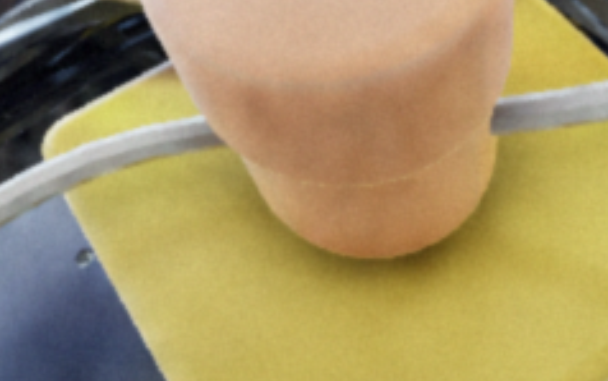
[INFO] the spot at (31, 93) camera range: 0.19 meters
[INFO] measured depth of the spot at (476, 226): 0.11 meters
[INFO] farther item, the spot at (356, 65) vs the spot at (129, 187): the spot at (129, 187)
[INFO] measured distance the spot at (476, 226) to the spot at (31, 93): 0.12 meters
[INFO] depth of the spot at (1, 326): 0.18 meters
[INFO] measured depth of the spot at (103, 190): 0.12 meters
